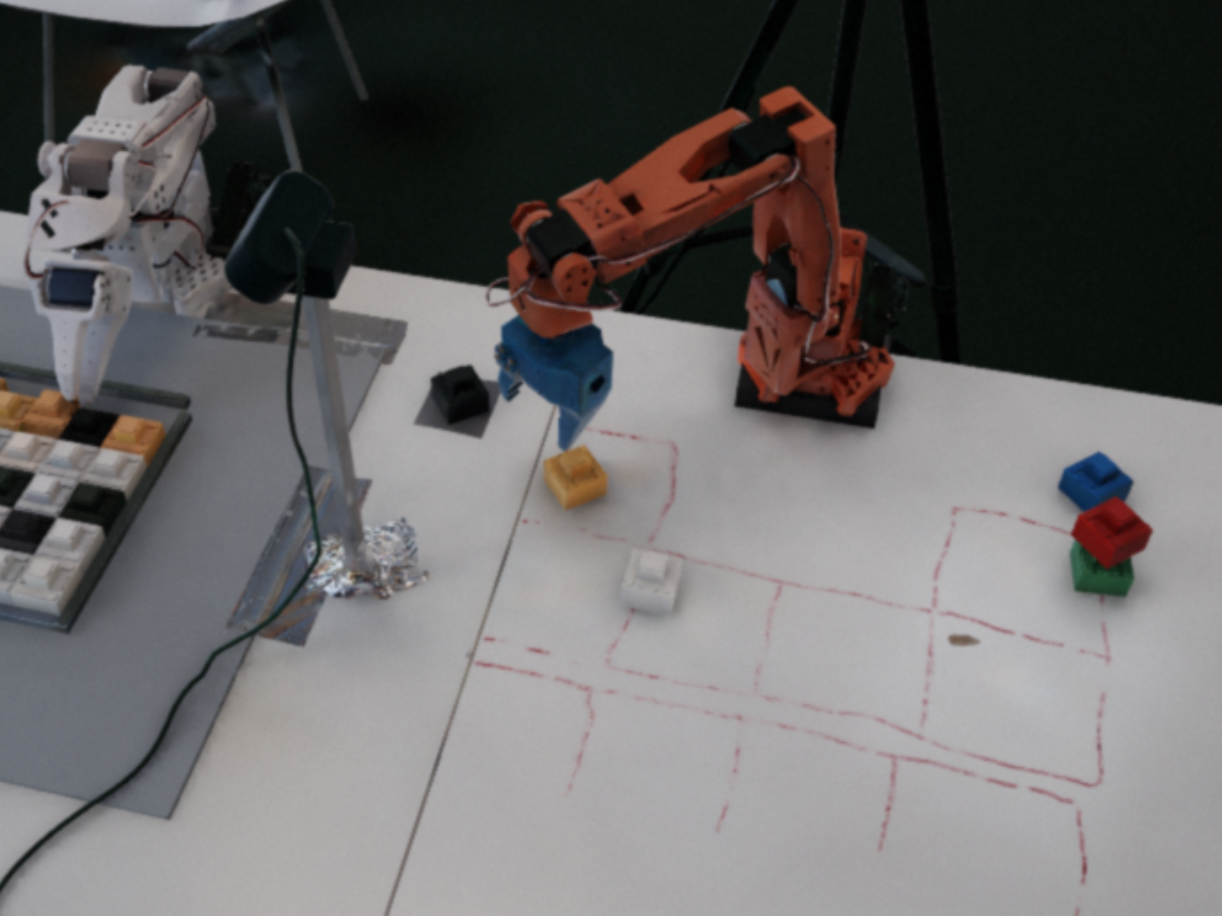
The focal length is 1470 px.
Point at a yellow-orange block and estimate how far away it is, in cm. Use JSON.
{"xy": [586, 474], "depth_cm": 98.6}
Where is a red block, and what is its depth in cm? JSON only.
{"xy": [1103, 538], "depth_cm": 90.8}
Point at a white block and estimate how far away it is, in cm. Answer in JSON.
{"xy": [653, 584], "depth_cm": 92.0}
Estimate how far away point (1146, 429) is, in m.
1.042
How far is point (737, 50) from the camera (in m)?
2.786
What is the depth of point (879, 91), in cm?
268.6
